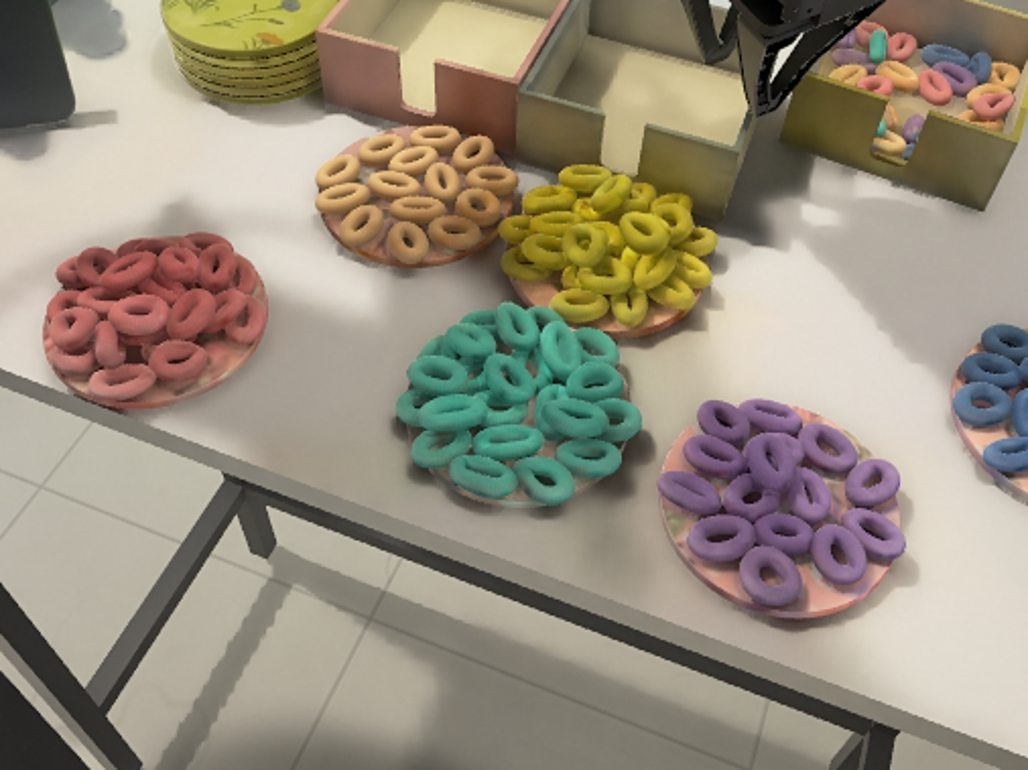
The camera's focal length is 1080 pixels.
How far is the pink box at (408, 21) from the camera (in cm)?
61.0
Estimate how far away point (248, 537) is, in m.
1.627
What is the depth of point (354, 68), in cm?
58.4
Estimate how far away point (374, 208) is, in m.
0.541
